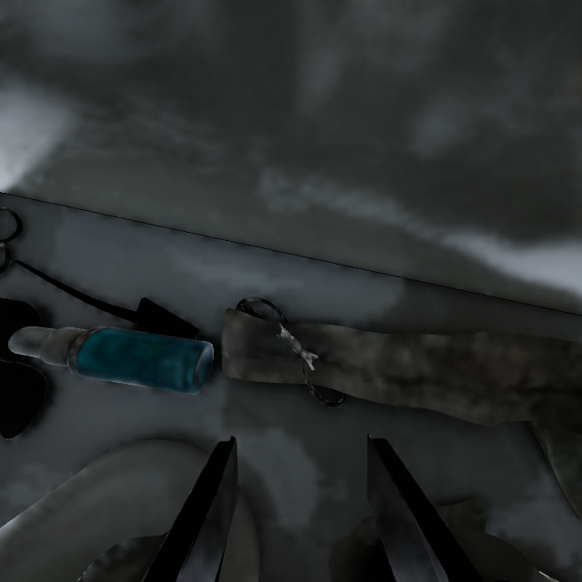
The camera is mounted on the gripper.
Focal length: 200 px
| Euclidean distance the scissors located at column 5, row 267 to the black tail comb located at column 177, row 326 (mm) | 121 |
| Euclidean distance the long flat strip located at column 436, row 366 to the small teal spray bottle located at column 115, row 353 (mm) | 162 |
| Euclidean distance pixel column 397, row 160 to pixel column 327, row 293 (mm) | 89 |
| Euclidean distance pixel column 480, row 477 to pixel column 100, row 428 (mm) | 221 |
